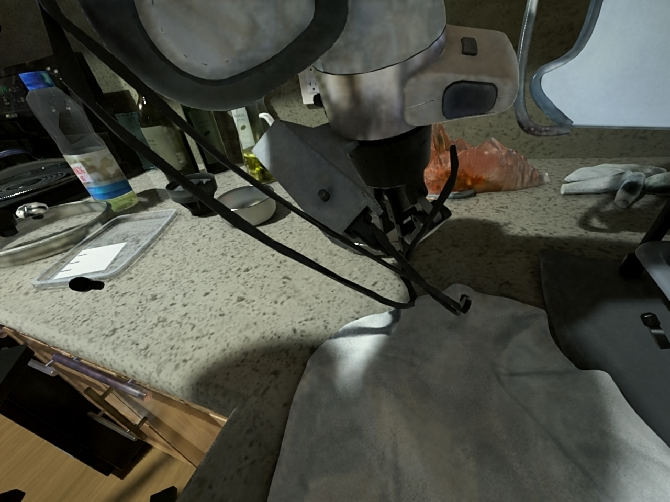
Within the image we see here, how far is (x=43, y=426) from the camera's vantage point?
749 mm

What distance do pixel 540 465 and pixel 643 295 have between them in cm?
22.1

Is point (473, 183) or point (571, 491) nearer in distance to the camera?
point (571, 491)

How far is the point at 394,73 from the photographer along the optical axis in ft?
0.520

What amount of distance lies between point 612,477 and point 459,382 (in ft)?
0.287

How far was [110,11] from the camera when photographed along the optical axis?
0.352 ft

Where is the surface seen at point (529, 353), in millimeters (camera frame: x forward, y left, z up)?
(225, -158, -84)

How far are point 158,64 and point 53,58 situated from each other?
39.41 inches

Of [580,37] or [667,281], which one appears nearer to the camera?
[667,281]

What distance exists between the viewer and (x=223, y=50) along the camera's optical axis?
0.393ft

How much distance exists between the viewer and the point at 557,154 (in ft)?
1.858

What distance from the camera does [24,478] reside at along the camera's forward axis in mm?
1006

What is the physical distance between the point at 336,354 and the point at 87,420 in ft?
3.445

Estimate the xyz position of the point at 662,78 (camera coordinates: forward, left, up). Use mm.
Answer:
(231, -274, 144)

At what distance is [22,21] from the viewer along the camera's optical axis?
835 millimetres

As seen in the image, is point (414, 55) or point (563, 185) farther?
point (563, 185)

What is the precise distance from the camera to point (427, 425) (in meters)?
0.189
